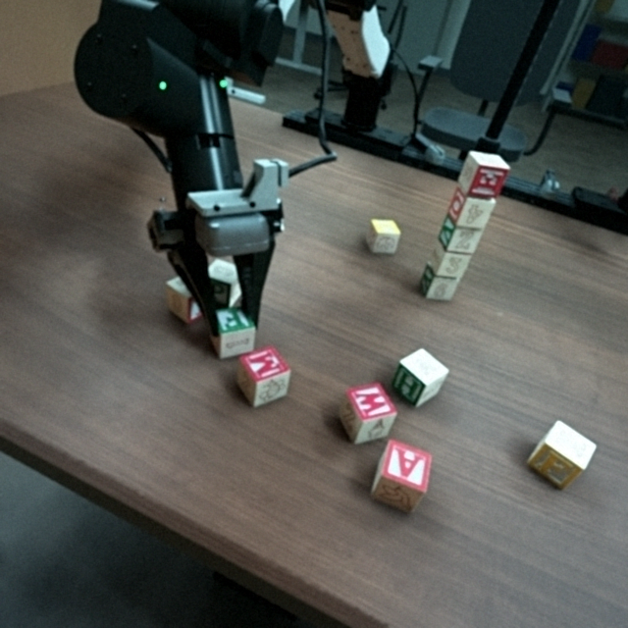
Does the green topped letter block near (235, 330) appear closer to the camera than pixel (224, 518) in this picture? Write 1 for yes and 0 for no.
0
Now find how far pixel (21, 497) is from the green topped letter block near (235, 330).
36.2 inches
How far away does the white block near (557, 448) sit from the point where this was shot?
13.1 inches
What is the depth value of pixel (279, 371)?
13.7 inches
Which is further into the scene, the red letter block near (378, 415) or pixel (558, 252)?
pixel (558, 252)
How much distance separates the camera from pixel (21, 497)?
38.6 inches
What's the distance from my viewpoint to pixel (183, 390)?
14.0 inches
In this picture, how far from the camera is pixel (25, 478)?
39.8 inches
